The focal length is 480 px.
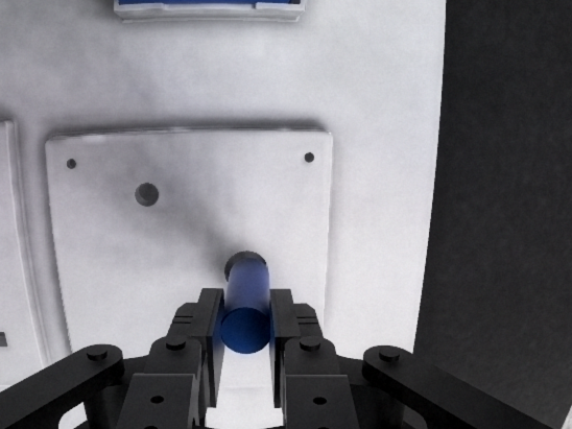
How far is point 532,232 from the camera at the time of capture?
22.1 centimetres

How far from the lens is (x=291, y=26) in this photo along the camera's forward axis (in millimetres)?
176

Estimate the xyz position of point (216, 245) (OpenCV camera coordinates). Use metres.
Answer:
(-0.027, 0.012, 0.185)

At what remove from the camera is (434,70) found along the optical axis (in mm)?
188

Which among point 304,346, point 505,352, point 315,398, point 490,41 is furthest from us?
point 505,352

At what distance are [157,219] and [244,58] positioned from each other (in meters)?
0.070

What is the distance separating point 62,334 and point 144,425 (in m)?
0.145

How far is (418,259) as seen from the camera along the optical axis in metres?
0.208

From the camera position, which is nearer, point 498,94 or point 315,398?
point 315,398

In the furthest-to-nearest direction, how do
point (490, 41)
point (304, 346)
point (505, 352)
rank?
point (505, 352), point (490, 41), point (304, 346)

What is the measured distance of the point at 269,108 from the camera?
183 mm

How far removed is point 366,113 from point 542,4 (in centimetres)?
10.8

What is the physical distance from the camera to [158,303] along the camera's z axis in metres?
0.187

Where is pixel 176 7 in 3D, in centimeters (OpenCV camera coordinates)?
(-3.7, -7.2, 15.2)

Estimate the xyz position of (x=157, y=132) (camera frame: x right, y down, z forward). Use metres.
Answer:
(-0.047, -0.031, 0.171)

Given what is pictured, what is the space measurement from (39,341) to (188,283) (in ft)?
0.243

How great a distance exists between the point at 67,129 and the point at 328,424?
0.152 m

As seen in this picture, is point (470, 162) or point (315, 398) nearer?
point (315, 398)

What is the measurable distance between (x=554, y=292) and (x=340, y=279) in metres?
0.129

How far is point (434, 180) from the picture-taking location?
8.13 inches

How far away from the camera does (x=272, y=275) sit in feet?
0.626

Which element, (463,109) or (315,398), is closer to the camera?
(315,398)

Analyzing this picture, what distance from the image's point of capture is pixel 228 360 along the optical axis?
0.198m
